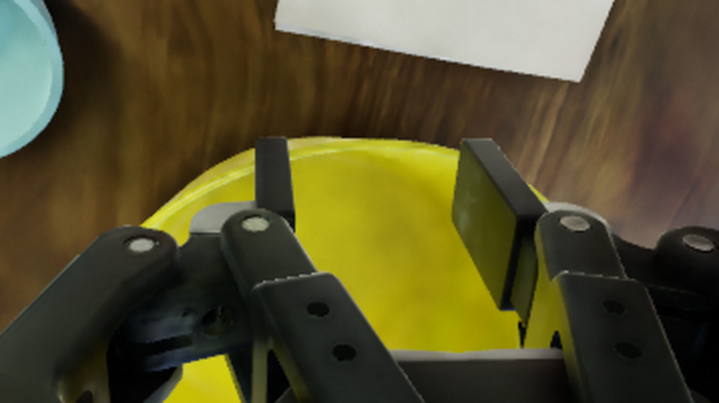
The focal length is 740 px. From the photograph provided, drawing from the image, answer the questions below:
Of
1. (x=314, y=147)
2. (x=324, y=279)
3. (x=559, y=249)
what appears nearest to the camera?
(x=324, y=279)

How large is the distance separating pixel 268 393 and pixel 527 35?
0.641 feet

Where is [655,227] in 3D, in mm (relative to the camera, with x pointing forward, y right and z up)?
(335, 127, -11)

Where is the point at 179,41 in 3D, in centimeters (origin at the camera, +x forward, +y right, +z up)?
(23.3, -5.8, 5.2)

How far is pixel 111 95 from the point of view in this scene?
23.5 cm

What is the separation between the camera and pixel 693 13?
0.932 feet

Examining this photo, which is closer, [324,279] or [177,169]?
[324,279]

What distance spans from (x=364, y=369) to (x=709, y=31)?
0.842 ft

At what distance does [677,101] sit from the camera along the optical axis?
303mm

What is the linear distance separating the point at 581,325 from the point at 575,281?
0.033 feet

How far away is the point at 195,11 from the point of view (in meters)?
0.229

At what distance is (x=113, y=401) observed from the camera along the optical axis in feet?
0.376

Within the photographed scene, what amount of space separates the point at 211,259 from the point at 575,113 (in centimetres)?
20.6

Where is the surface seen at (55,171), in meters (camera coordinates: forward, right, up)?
(0.242, -0.103, 0.010)

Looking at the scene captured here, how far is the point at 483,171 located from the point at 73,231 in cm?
16.3

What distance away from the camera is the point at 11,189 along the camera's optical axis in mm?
241

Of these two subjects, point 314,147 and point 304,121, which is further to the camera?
point 304,121

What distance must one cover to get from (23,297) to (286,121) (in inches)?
4.60

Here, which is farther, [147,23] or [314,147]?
[147,23]

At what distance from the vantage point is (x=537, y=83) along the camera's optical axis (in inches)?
11.03

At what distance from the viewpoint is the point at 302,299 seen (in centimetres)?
9.7

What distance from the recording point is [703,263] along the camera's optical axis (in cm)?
12.3

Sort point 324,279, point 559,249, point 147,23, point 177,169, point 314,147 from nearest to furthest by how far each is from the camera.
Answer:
1. point 324,279
2. point 559,249
3. point 314,147
4. point 147,23
5. point 177,169
